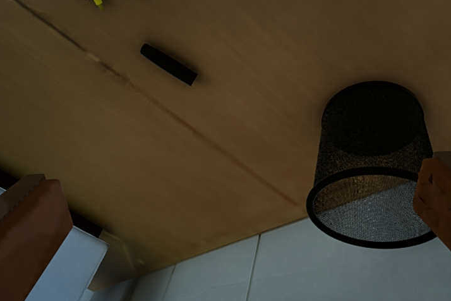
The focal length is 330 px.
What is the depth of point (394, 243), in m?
0.242
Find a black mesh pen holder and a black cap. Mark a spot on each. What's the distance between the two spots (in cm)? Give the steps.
Black mesh pen holder: at (387, 112), depth: about 23.1 cm
Black cap: at (165, 60), depth: about 28.3 cm
Difference across the image: about 17.4 cm
Depth difference = 28.3 - 23.1 = 5.2 cm
Straight-line distance = sqrt(difference across the image^2 + depth difference^2) = sqrt(17.4^2 + 5.2^2) = 18.2 cm
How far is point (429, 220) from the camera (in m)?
0.062
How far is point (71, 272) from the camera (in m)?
0.539
